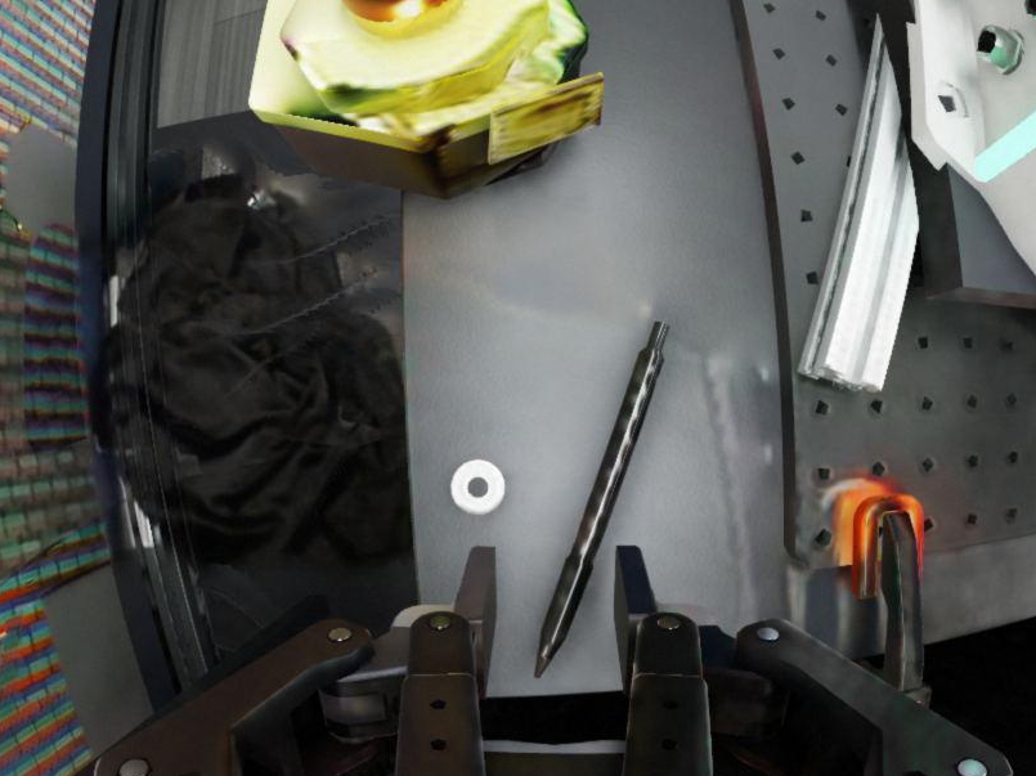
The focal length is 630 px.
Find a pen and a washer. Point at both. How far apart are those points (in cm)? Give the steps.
Pen: at (587, 550), depth ≈ 22.9 cm
Washer: at (474, 505), depth ≈ 23.6 cm
Difference in the image plane ≈ 4.5 cm
Depth difference = 23.6 - 22.9 = 0.7 cm
Total distance = √(difference in the image plane² + depth difference²) = √(4.5² + 0.7²) = 4.6 cm
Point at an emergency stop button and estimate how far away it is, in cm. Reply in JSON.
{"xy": [390, 83], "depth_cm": 16.1}
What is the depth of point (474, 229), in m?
0.24
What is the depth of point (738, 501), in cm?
24.1
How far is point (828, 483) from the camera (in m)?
0.23
